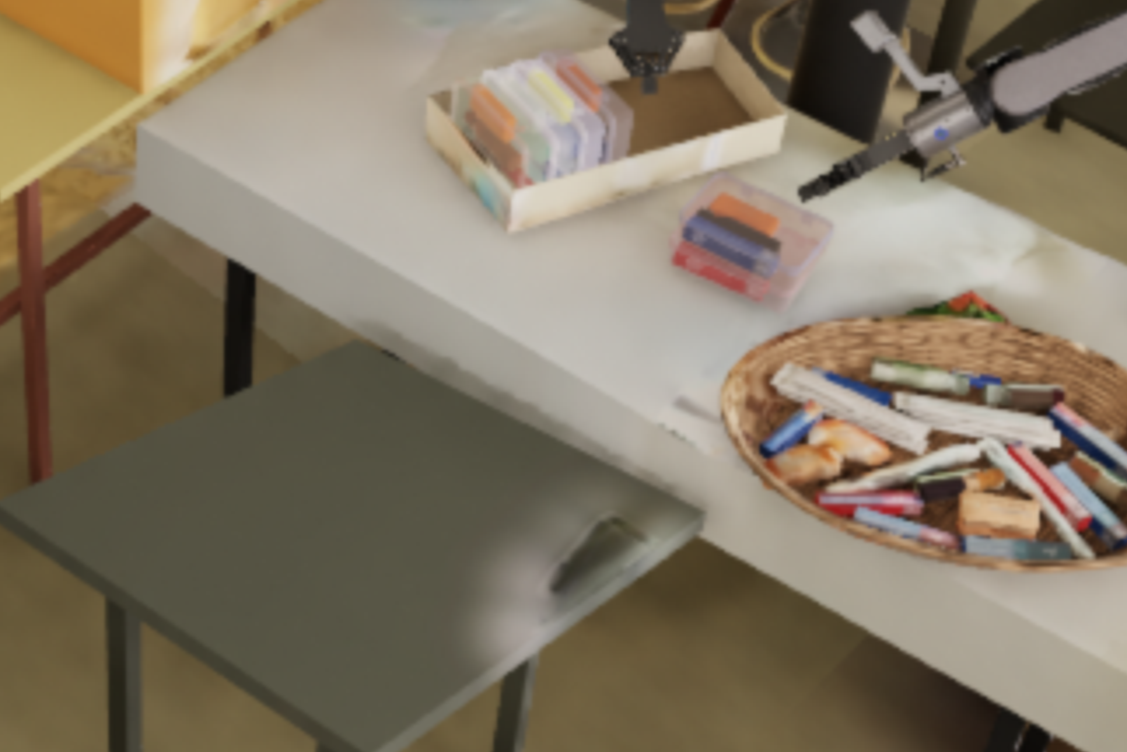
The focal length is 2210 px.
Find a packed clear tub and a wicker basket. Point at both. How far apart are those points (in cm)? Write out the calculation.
Packed clear tub: at (796, 243), depth ≈ 256.6 cm
Wicker basket: at (1034, 351), depth ≈ 249.6 cm
Difference across the image ≈ 28.2 cm
Depth difference = 256.6 - 249.6 = 7.0 cm
Distance = sqrt(difference across the image^2 + depth difference^2) = sqrt(28.2^2 + 7.0^2) = 29.1 cm
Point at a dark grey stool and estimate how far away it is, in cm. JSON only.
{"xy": [362, 585], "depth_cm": 230.8}
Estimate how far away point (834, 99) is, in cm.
293.9
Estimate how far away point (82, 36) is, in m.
2.805
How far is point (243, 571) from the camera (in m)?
2.311
